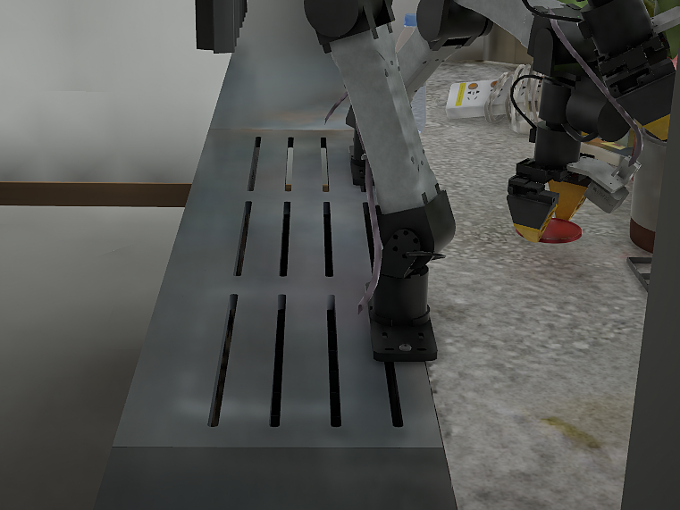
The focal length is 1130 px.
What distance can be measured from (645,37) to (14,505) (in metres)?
1.751

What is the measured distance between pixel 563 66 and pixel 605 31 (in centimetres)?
31.5

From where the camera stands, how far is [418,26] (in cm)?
160.5

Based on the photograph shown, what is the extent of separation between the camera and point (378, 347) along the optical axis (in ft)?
4.005

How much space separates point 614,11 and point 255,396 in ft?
1.675

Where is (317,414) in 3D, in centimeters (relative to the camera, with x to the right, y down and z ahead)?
(-2.2, 15.6, 110.3)

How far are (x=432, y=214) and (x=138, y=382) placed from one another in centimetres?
35.7

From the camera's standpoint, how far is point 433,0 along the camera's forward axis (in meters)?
1.560

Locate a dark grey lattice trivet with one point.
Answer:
(632, 260)

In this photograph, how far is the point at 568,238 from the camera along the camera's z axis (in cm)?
144.8

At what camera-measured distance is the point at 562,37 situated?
1309mm

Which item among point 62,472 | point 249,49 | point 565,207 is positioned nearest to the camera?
point 565,207

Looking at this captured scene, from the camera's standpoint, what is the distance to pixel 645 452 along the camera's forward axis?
1.072 ft

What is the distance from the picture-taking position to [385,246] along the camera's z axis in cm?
123.4

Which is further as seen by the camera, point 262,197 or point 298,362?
point 262,197

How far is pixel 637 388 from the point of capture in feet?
1.099

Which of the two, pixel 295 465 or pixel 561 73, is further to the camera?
pixel 561 73

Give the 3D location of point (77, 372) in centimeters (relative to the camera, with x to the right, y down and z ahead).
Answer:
(-67.4, 30.0, 290.9)
